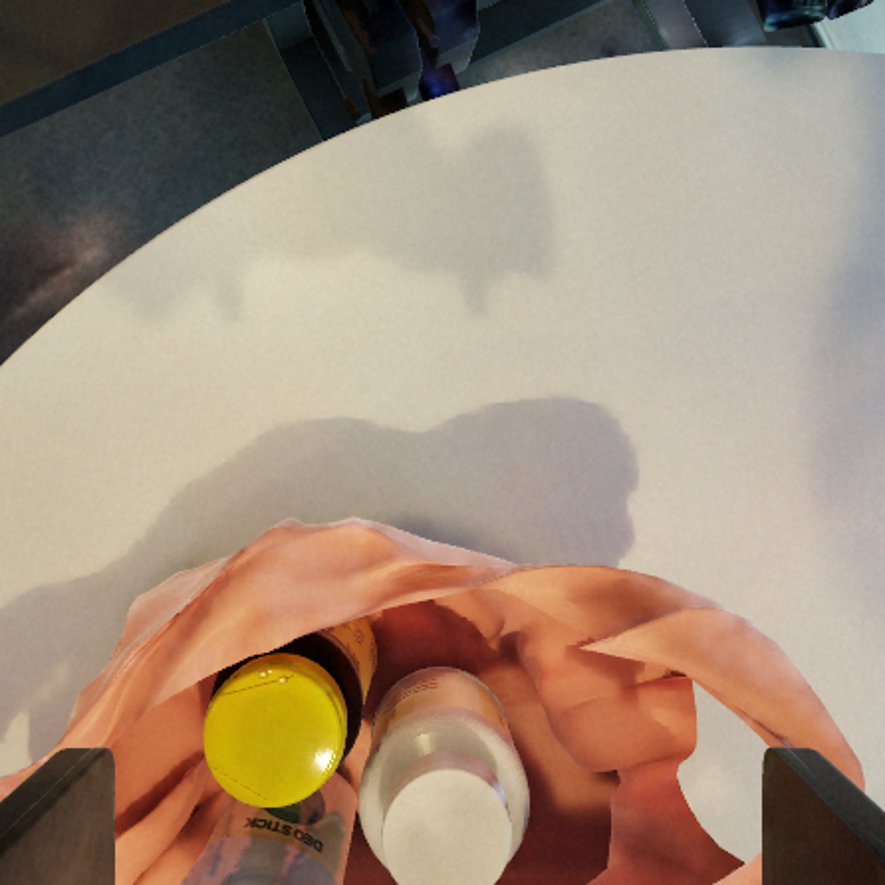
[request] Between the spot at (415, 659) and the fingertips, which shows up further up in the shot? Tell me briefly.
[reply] The spot at (415, 659) is further up in the shot.
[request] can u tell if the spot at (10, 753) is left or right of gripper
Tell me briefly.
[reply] From what I can see, left.
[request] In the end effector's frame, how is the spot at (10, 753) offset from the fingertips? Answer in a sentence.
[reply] Move the gripper 17.1 centimetres left, 8.6 centimetres down and 23.6 centimetres forward.
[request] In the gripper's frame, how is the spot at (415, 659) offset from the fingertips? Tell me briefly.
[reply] Move 0.7 centimetres left, 4.9 centimetres down and 23.8 centimetres forward.
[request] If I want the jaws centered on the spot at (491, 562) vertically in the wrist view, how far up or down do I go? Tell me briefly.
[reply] Roughly 0.7 centimetres up.
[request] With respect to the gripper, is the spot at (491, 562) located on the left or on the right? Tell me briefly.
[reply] Right, that's it.
